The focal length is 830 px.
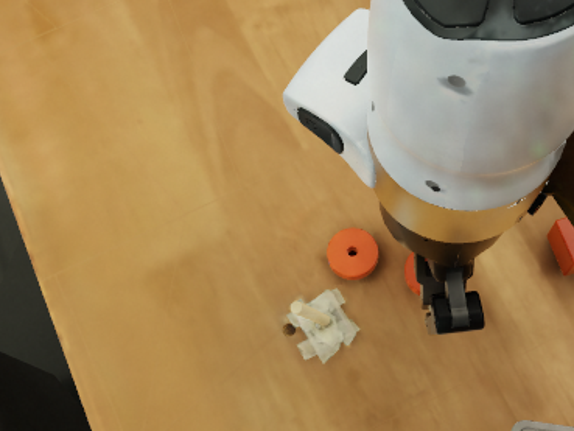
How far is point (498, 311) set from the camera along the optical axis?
1.898 feet

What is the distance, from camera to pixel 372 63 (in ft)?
0.985

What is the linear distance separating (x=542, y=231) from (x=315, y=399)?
0.667 feet

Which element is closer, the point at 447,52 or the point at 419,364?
the point at 447,52

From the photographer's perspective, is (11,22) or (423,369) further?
(11,22)

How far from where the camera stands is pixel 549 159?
339 mm

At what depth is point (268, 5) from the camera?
684 millimetres

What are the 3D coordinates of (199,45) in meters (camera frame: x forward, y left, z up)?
(0.677, 0.071, 0.138)

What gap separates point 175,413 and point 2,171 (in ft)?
0.779

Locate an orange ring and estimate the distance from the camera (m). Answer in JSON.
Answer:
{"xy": [349, 269], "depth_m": 0.589}

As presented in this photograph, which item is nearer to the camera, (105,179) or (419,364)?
(419,364)

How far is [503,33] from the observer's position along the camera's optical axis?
24.0 centimetres

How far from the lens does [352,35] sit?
40.8 cm

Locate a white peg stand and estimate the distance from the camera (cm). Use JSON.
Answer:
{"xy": [319, 329], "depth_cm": 58.3}

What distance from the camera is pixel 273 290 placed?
0.601m

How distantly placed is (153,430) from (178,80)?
0.273 metres

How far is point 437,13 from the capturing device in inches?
9.75

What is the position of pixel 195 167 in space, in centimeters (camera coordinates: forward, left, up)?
(64.1, 7.1, 3.7)

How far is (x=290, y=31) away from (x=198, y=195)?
0.156 meters
